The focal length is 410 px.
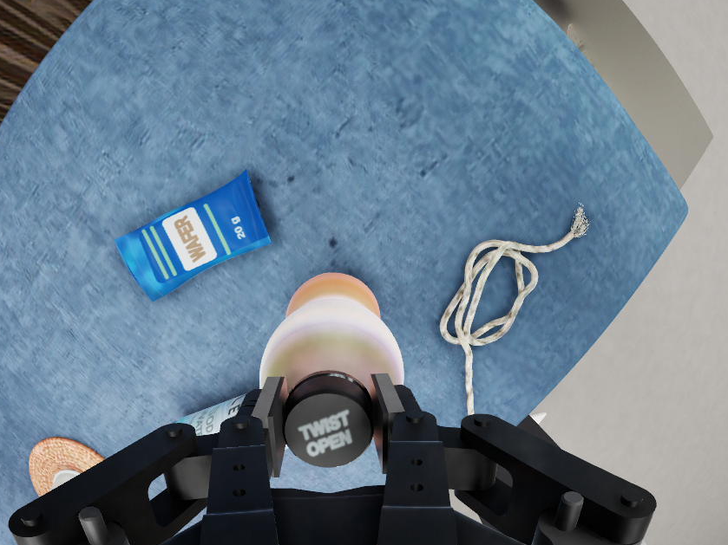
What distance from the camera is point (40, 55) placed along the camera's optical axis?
0.456 meters

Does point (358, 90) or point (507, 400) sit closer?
point (358, 90)

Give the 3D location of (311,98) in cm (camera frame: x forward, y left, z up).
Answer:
(31.4, 4.2, 14.4)

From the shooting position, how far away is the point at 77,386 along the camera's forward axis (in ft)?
1.085

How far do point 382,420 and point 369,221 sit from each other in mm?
233

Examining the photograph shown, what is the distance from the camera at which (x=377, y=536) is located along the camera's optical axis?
62mm

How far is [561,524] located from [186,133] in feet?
1.155

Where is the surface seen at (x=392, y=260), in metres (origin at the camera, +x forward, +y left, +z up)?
(0.339, -0.024, 0.010)

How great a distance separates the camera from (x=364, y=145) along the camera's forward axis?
1.062ft

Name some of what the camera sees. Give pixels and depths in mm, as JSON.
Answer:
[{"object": "blue snack packet", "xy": [195, 243], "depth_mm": 299}, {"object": "knotted rope", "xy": [515, 250], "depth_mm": 340}]

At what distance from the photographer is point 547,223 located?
13.62 inches

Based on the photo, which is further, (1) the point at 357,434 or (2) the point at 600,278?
(2) the point at 600,278

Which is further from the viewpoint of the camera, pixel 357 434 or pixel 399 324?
pixel 399 324

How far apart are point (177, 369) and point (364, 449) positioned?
268mm

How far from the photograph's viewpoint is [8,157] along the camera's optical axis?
0.955 ft

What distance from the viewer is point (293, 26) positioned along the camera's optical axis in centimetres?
30.3

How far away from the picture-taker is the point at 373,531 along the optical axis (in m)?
0.064

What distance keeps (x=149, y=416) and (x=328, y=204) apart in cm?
26.4
